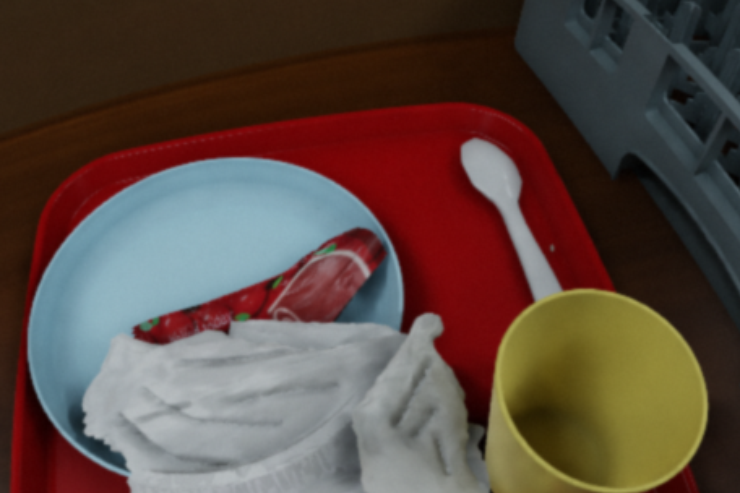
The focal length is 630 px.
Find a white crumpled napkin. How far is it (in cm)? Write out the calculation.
Pixel: (401, 406)
Endpoints: (358, 449), (467, 418)
Size in pixels = √((467 - 358)² + (449 - 418)²) = 113 px
Real size ≈ 4.6 cm
Depth = focal length · real size / size in pixels = 630 · 4.6 / 113 = 25.6 cm
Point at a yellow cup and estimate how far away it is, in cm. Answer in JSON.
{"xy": [610, 375], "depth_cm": 24.8}
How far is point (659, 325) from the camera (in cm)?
21.6
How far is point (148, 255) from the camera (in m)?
0.323
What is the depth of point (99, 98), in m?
0.402
